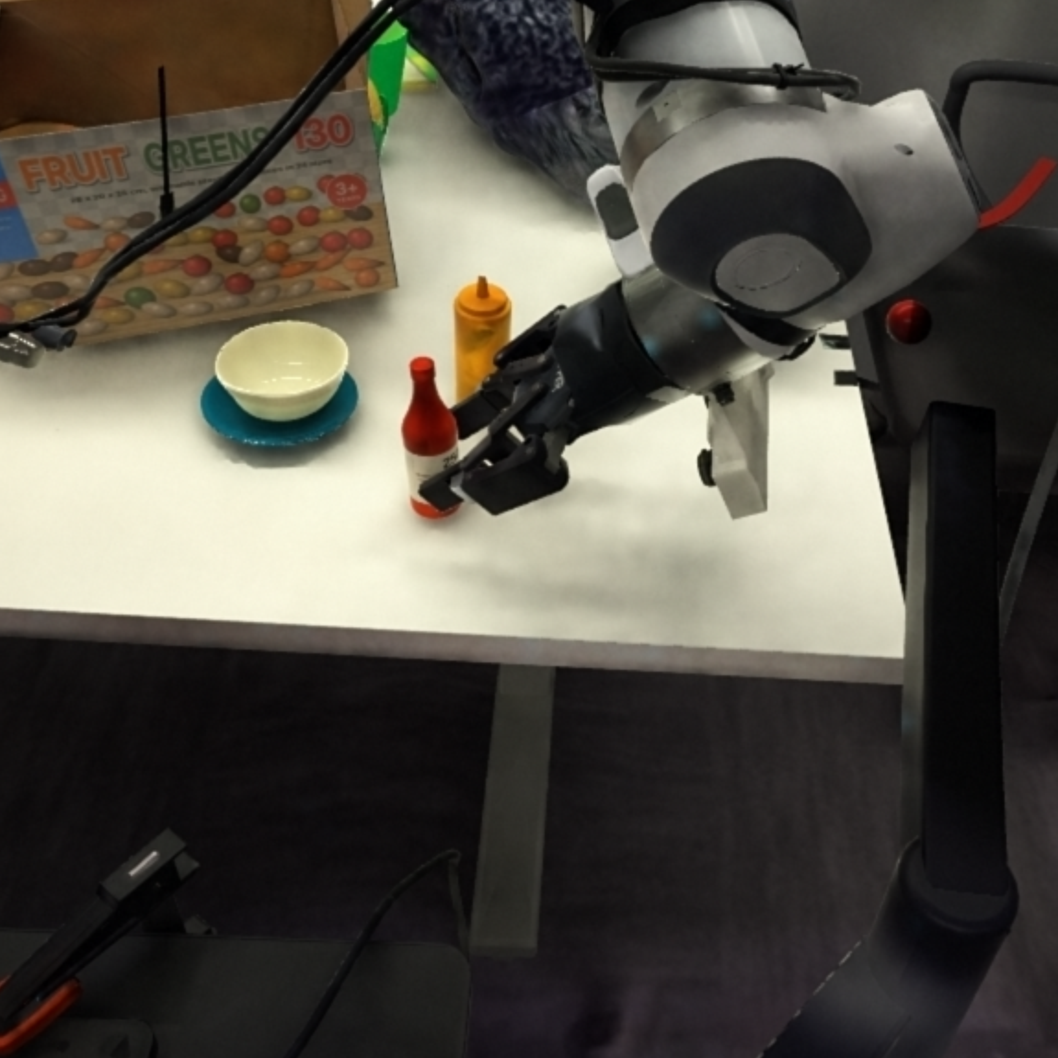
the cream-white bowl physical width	8.0 centimeters
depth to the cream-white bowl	80.4 centimeters
